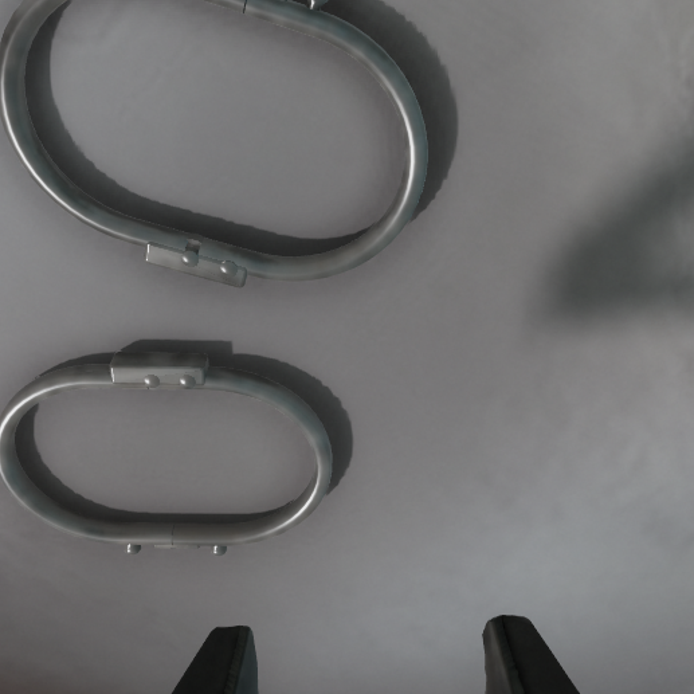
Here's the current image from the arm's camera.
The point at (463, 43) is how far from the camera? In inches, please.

4

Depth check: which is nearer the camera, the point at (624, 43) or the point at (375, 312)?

point at (624, 43)

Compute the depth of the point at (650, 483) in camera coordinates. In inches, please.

6

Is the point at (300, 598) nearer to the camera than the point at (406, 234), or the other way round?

point at (406, 234)

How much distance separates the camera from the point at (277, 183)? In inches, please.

5

